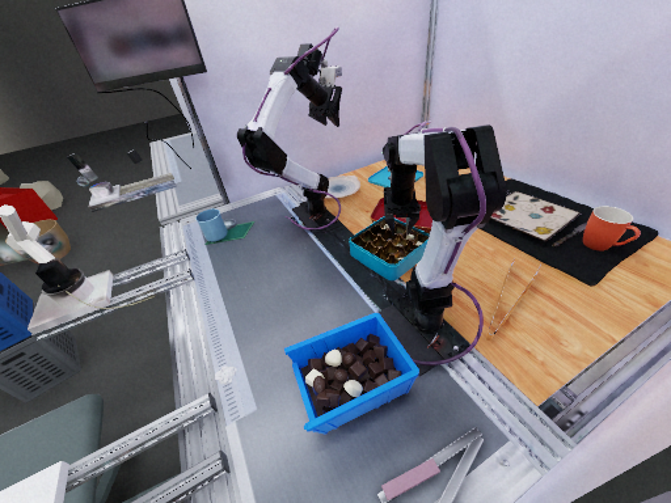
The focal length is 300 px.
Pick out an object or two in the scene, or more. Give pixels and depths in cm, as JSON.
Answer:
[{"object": "rectangular floral plate", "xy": [552, 222], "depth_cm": 93.2}, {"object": "blue chocolate box", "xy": [402, 266], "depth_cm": 81.9}, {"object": "blue bin", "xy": [321, 343], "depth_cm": 59.6}, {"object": "orange mug", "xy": [606, 227], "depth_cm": 77.4}]

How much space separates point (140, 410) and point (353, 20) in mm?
1932

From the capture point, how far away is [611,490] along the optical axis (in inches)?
39.76

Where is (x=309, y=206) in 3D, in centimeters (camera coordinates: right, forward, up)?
(-9.4, 109.1, 16.7)

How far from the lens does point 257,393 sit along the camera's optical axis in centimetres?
61.9

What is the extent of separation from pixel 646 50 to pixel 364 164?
99.3cm

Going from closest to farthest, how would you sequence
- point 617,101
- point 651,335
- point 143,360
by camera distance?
point 651,335 < point 617,101 < point 143,360

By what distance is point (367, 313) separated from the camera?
748 mm

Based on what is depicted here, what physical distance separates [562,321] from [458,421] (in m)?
0.359

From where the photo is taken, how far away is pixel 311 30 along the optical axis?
1076 mm

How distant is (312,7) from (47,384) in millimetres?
2141

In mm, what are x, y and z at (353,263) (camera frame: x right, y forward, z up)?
(54, 895, -38)

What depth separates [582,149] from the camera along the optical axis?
97.2 centimetres

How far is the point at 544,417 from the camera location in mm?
533

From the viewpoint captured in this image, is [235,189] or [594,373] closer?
[594,373]

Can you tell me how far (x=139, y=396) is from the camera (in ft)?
4.786

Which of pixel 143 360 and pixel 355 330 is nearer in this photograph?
pixel 355 330

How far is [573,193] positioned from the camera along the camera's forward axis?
104.5 cm
